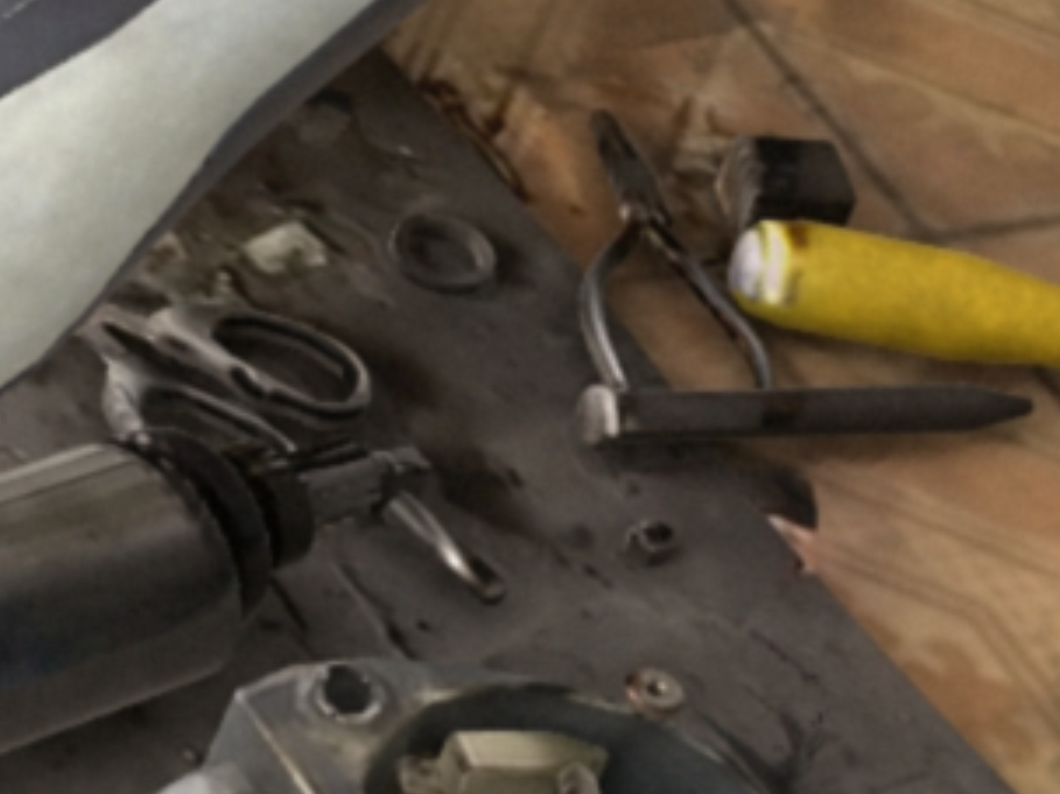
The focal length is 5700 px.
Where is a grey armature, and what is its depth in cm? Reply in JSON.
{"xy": [138, 526], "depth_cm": 120.2}
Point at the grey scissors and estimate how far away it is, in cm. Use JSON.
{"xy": [131, 376], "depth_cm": 130.9}
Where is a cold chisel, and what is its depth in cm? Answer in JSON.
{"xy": [690, 410], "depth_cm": 133.6}
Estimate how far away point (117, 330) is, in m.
1.332
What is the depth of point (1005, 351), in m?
1.388
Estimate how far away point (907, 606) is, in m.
1.327
